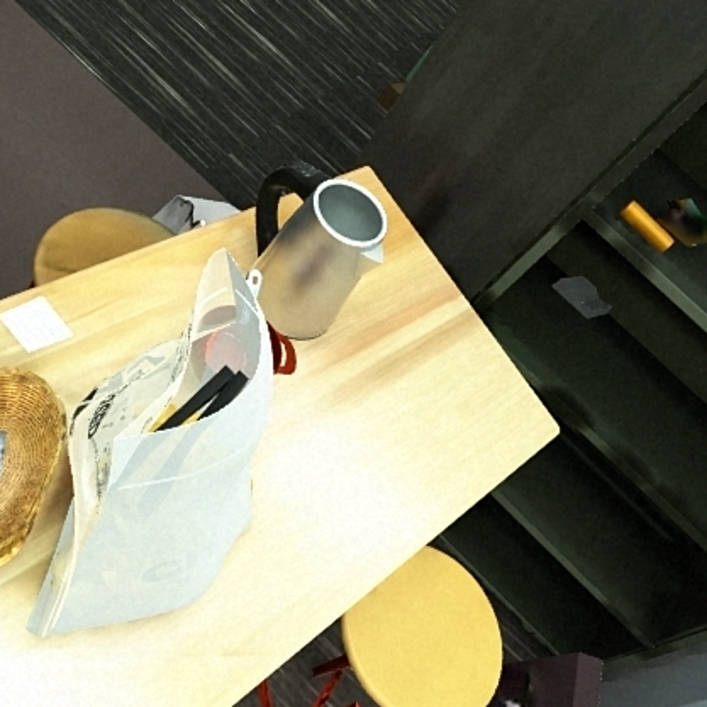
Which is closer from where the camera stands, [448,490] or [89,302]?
[89,302]

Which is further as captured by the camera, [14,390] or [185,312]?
[185,312]

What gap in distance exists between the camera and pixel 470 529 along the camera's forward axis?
2406mm

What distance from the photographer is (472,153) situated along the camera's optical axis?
1.666 metres

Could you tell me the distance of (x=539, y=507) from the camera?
216.9 cm

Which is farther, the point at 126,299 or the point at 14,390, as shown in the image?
the point at 126,299

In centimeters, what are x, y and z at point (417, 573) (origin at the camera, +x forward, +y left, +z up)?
(157.8, -11.2, -39.7)

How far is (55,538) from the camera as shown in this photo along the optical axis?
39.28 inches

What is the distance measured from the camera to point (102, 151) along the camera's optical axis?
2599 mm

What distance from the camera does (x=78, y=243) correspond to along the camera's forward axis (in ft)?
5.238

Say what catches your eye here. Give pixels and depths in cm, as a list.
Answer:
- wicker basket (22, 514): 93.3 cm
- translucent plastic bag (168, 521): 77.0 cm
- stool (451, 629): 155.1 cm
- silver jug (333, 211): 116.8 cm

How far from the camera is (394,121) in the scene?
67.83 inches

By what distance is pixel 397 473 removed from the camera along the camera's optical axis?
1.276 meters

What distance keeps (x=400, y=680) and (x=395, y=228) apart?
0.776 metres

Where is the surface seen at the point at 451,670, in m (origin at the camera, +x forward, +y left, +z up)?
(1.510, -0.164, -0.543)

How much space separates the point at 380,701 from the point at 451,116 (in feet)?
3.462

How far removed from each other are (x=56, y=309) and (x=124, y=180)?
5.045 feet

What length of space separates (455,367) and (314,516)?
1.305ft
